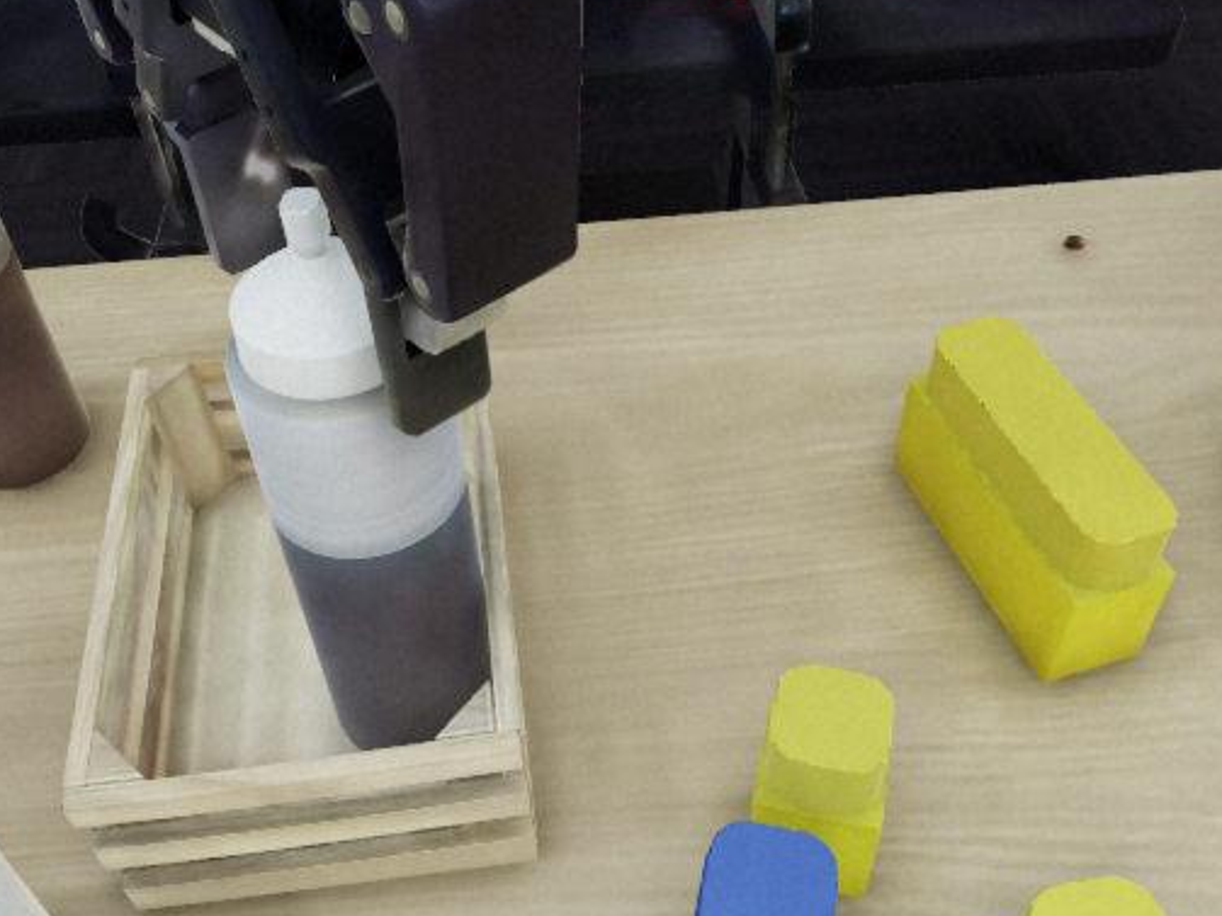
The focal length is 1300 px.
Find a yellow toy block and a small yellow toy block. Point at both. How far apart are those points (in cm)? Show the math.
Yellow toy block: pixel (1072, 509), depth ≈ 34.6 cm
Small yellow toy block: pixel (836, 756), depth ≈ 30.1 cm
Offset in the image plane ≈ 9.2 cm
Depth offset = 34.6 − 30.1 = 4.5 cm
Total distance = √(offset in the image plane² + depth offset²) = √(9.2² + 4.5²) = 10.2 cm
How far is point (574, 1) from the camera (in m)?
0.180
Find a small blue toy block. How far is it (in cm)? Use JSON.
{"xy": [788, 900], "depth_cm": 27.8}
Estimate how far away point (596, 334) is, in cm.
49.5
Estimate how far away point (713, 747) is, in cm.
37.1
